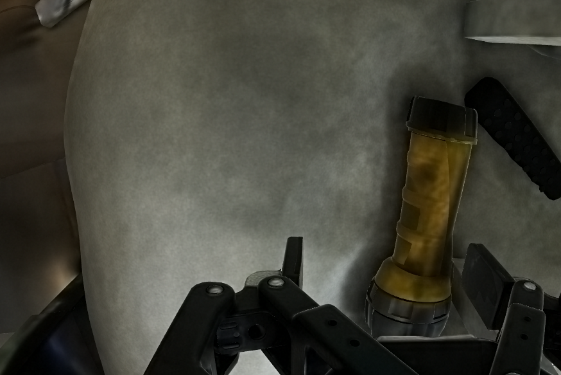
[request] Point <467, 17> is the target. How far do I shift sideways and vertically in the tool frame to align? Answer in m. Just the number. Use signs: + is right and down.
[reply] 0.089, -0.135
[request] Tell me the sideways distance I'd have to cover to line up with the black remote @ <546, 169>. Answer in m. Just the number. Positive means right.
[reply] 0.186
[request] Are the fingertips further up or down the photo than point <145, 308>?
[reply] Up
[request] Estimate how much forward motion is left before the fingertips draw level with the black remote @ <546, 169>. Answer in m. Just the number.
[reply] 0.154
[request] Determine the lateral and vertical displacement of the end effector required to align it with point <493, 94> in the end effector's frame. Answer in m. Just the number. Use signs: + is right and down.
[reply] 0.114, -0.073
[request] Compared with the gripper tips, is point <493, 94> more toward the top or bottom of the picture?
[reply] Top
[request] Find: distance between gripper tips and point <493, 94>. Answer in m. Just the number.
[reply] 0.195
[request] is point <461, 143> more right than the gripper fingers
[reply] Yes
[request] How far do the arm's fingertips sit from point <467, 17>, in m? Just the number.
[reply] 0.217
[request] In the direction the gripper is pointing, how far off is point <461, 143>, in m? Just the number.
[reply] 0.108
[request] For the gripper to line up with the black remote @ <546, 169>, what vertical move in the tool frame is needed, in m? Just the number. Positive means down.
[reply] -0.008
